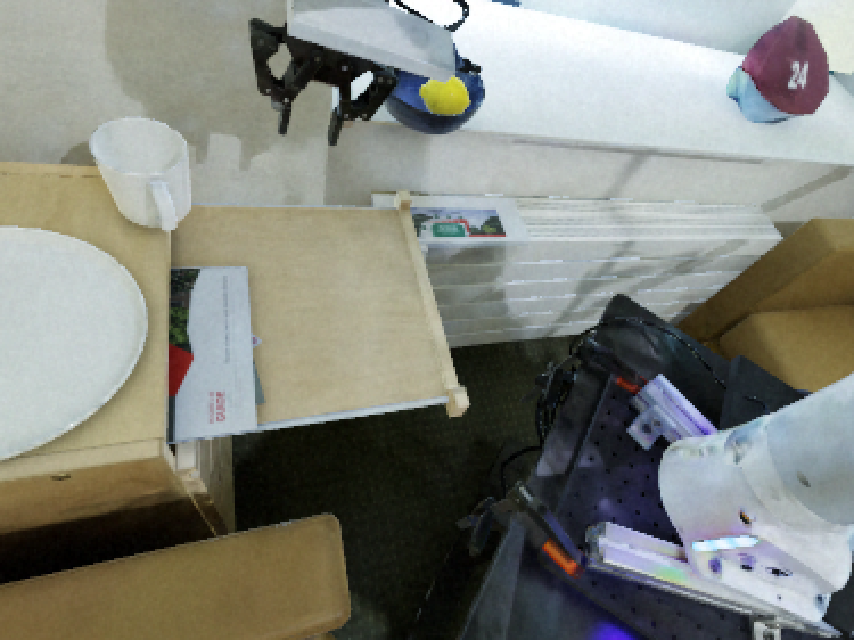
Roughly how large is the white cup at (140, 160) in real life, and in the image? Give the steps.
Actual span ≈ 12.2 cm
Opposite edges: (140, 118), (140, 225)
Apparent span = 225 − 118 = 107 px
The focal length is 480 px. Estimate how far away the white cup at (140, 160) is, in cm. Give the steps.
Distance = focal length × actual span / apparent span = 480 × 12.2 / 107 = 54.7 cm
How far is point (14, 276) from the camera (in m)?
0.510
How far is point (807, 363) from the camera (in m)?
1.316
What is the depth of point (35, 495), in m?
0.471
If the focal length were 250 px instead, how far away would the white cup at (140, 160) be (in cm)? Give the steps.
Distance = focal length × actual span / apparent span = 250 × 12.2 / 107 = 28.5 cm
